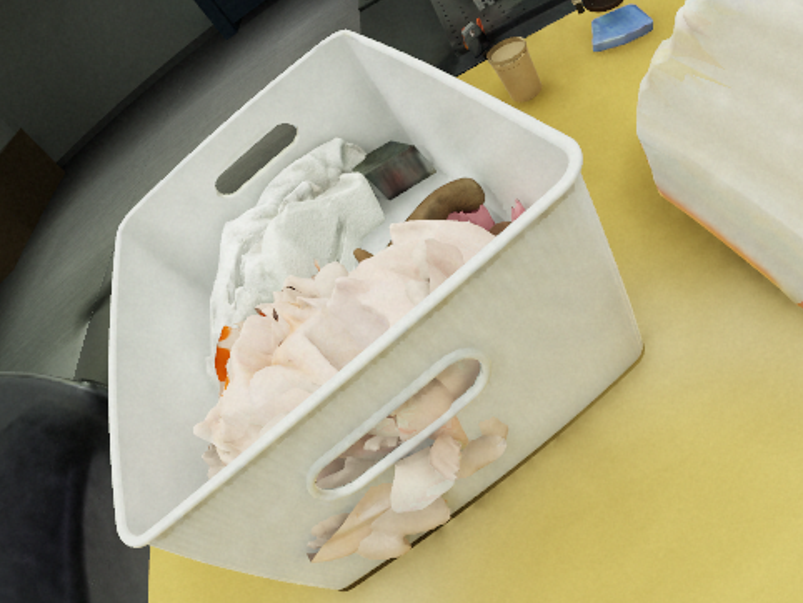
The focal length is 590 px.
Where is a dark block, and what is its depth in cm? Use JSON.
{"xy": [385, 162], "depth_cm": 54.7}
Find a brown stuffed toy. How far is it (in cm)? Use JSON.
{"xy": [443, 195], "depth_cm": 43.0}
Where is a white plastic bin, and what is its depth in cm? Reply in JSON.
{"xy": [555, 302], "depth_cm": 27.4}
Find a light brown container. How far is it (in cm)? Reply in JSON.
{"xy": [518, 64], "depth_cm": 55.1}
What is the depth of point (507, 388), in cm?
29.0
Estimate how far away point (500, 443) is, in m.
0.303
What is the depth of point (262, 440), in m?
0.227
